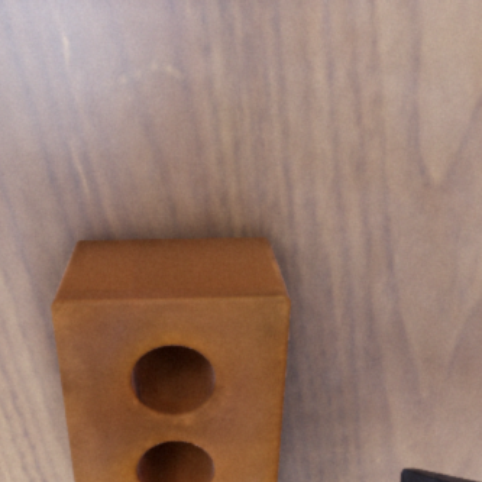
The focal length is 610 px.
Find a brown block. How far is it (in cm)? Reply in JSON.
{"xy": [161, 374], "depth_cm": 16.6}
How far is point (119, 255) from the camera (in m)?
0.158
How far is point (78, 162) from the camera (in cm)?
15.9
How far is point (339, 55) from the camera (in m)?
0.148
